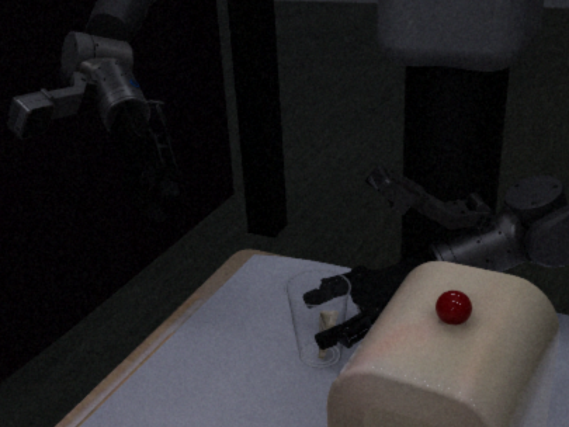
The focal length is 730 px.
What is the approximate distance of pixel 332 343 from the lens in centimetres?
77.4

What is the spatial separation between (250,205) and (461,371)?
198.1 cm

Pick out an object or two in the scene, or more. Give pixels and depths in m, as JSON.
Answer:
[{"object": "cream drawer cabinet", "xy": [392, 410], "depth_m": 0.491}, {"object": "clear plastic cup", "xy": [318, 313], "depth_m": 0.769}]

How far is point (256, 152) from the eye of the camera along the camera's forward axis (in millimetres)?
2336

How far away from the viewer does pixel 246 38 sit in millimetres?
2168

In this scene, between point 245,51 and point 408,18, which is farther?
point 245,51

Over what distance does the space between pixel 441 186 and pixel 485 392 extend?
55.5 centimetres

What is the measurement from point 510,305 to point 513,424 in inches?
3.86

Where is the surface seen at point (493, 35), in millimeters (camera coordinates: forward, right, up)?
(867, 238, 203)

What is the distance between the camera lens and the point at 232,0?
84.00 inches

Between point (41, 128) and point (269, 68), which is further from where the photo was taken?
point (269, 68)

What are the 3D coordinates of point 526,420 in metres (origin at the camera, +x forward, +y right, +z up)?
(0.506, 0.163, -0.140)

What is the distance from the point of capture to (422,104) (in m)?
0.964

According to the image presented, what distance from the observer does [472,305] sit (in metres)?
0.545

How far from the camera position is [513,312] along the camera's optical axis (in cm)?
54.0

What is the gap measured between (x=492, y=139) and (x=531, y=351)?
0.500 meters

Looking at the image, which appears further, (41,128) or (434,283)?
(41,128)

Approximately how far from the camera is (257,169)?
7.752ft
